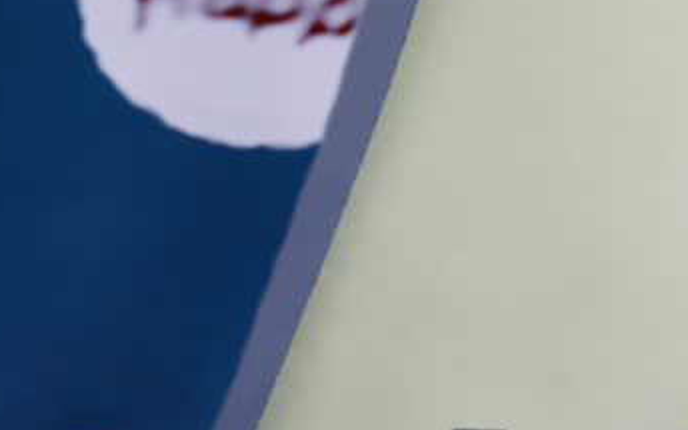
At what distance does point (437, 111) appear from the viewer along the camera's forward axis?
0.150m

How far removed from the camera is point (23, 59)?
13.2cm

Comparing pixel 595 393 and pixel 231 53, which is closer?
pixel 231 53

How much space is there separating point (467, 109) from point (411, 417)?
0.236 ft

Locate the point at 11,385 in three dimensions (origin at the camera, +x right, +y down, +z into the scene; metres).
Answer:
(-0.063, 0.032, 0.159)

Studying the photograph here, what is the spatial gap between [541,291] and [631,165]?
32mm

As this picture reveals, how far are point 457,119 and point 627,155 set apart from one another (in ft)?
0.117

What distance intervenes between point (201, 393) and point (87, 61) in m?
0.069

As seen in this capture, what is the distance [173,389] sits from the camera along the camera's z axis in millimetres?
165

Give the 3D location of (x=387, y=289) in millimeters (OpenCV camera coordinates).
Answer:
(9, 15, 166)

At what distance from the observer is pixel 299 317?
16.1 cm

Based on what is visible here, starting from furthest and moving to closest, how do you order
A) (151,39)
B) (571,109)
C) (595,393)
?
(595,393)
(571,109)
(151,39)

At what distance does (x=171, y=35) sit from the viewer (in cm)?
13.3

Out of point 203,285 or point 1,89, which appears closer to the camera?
point 1,89

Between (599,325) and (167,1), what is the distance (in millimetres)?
111

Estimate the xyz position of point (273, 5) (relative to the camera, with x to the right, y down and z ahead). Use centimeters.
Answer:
(-1.1, -3.3, 13.3)

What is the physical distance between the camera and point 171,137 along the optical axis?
14.1 centimetres

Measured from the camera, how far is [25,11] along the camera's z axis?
5.08 inches

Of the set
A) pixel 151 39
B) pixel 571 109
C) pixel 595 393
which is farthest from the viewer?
pixel 595 393

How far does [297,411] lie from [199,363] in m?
0.027

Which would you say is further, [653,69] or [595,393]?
[595,393]

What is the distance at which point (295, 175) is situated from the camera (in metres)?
0.147

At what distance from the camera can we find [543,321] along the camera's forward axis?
0.175 m
